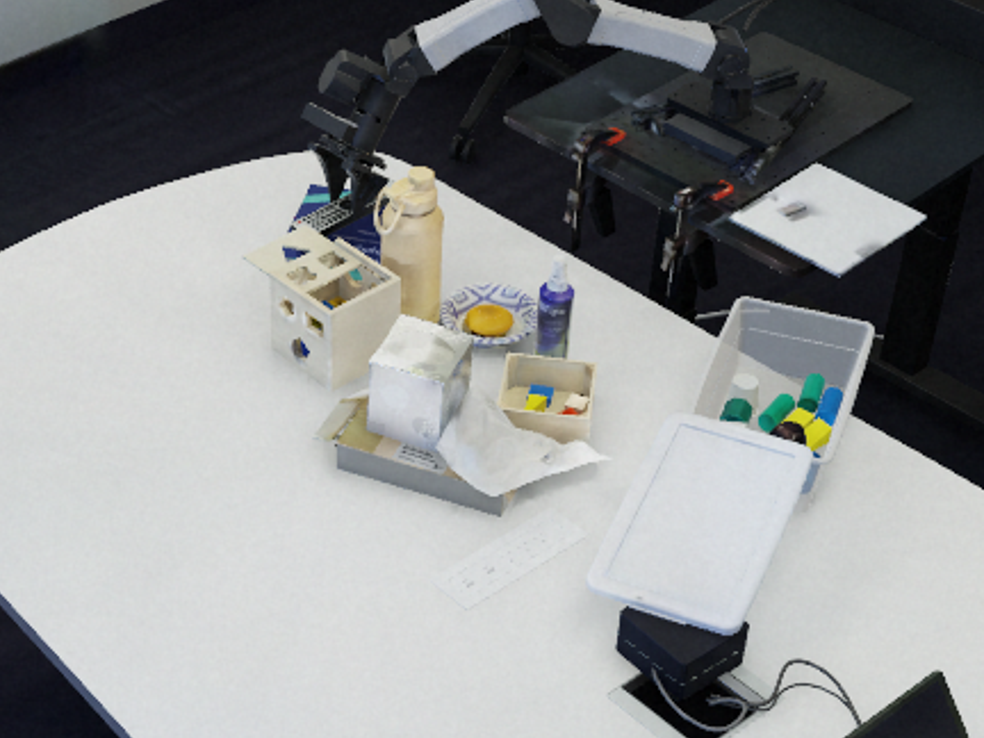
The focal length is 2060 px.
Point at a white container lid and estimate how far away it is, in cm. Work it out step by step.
Position in the image: (684, 493)
Edges: (628, 489), (776, 552)
Apparent size = √((776 − 628)² + (552 − 489)²) = 161 px
True size ≈ 20.8 cm
Distance from the camera = focal length × true size ÷ apparent size = 2060 × 20.8 ÷ 161 = 266.1 cm
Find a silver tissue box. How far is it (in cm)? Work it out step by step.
Position in the image: (411, 361)
Edges: (398, 441), (435, 323)
Apparent size = √((435 − 398)² + (441 − 323)²) = 124 px
True size ≈ 17.1 cm
Distance from the camera = focal length × true size ÷ apparent size = 2060 × 17.1 ÷ 124 = 284.1 cm
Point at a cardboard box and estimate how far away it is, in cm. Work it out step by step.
Position in the image: (420, 474)
Edges: (328, 415), (481, 512)
Apparent size = √((481 − 328)² + (512 − 415)²) = 181 px
True size ≈ 26.7 cm
Distance from the camera = focal length × true size ÷ apparent size = 2060 × 26.7 ÷ 181 = 303.9 cm
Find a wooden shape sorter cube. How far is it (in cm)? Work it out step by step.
Position in the image: (379, 313)
Edges: (278, 353), (350, 244)
Apparent size = √((350 − 278)² + (353 − 244)²) = 131 px
True size ≈ 19.5 cm
Distance from the camera = focal length × true size ÷ apparent size = 2060 × 19.5 ÷ 131 = 306.6 cm
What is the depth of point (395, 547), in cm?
277.4
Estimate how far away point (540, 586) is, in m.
2.711
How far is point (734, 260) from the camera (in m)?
4.540
